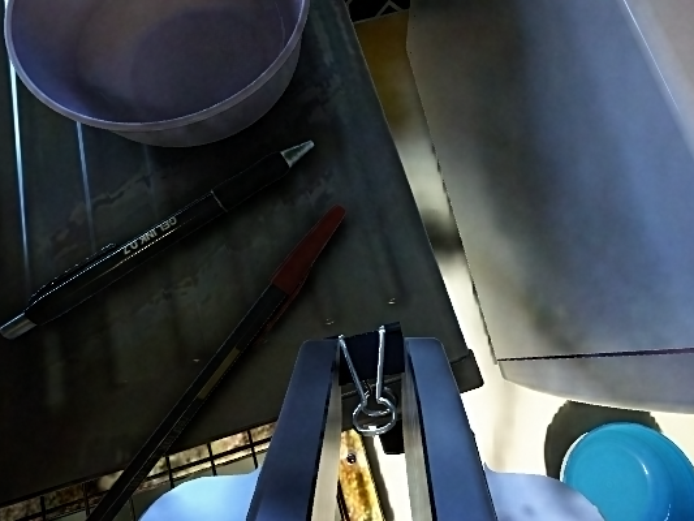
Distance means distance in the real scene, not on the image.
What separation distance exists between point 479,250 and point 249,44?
0.247m

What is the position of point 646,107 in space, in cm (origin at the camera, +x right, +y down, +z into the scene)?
(10.7, -5.5, 13.4)

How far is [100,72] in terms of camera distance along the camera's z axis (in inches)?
7.47

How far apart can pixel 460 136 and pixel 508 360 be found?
200 millimetres

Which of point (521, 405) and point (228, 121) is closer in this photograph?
point (228, 121)

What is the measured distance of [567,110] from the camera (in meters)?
0.180

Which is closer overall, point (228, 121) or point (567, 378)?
point (228, 121)

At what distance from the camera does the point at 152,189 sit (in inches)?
7.15

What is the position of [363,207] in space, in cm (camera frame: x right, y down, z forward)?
(0.8, -2.3, 17.2)

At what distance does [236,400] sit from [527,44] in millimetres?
223

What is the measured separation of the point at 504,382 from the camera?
0.384m

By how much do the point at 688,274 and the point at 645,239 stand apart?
0.071 feet

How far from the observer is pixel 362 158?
0.179m

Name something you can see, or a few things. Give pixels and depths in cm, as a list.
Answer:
- pen (86,281): 16.3 cm
- wire rack (233,451): 25.7 cm
- small binder clip (357,360): 7.2 cm

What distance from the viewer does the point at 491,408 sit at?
37.9cm

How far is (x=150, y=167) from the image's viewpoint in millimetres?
184

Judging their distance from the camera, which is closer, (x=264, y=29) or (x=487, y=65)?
(x=264, y=29)

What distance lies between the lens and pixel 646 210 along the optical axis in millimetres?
144
